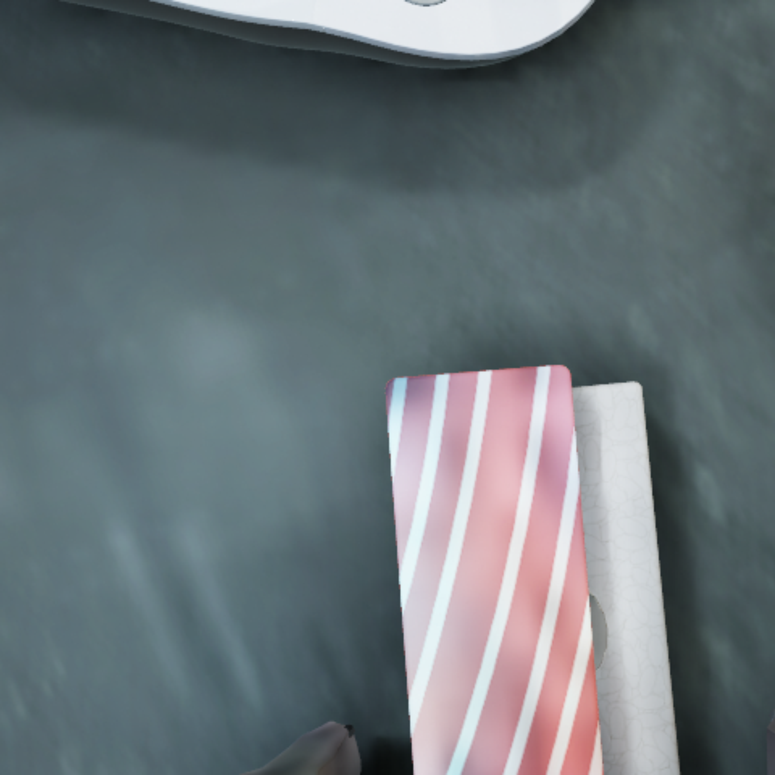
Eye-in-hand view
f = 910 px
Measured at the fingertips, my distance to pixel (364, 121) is 109 millimeters.
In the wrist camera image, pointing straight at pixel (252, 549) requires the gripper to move up.
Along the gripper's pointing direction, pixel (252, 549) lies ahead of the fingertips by 22 millimeters.
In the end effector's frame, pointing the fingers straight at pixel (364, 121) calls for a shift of 33 millimeters left and 89 millimeters up.
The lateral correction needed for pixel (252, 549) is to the left.
